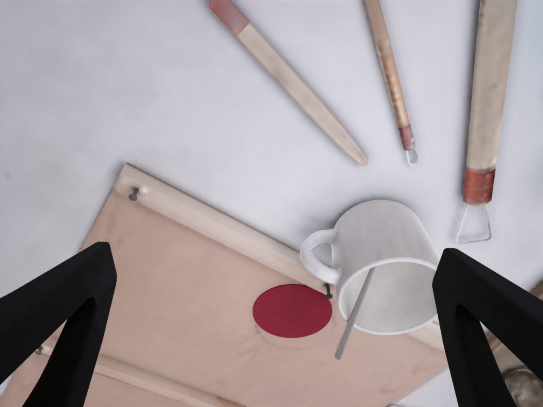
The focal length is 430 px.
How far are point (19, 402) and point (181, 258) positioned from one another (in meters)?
0.39

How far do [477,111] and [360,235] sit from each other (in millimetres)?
132

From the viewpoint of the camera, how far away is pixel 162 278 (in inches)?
17.93

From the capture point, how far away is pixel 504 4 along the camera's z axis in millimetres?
283

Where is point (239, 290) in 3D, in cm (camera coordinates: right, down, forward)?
(-3.5, 9.4, 46.4)

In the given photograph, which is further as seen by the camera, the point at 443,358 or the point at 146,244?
the point at 443,358

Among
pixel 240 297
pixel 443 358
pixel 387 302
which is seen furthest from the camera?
pixel 443 358

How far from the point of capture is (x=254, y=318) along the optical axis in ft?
1.60

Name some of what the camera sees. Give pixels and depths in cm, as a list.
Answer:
- red round coaster (306, 319): 48.8 cm
- metal spoon (347, 332): 35.6 cm

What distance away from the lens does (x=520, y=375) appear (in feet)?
1.60

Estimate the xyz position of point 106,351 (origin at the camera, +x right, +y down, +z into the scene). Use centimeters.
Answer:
(-20.5, 18.5, 53.1)

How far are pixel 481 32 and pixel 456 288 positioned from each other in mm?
260

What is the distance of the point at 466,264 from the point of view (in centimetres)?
10.0

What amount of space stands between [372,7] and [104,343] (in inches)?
18.51

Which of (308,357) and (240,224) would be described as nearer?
(240,224)

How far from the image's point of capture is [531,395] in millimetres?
471

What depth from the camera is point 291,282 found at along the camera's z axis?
45.6cm

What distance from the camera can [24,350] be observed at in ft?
0.26
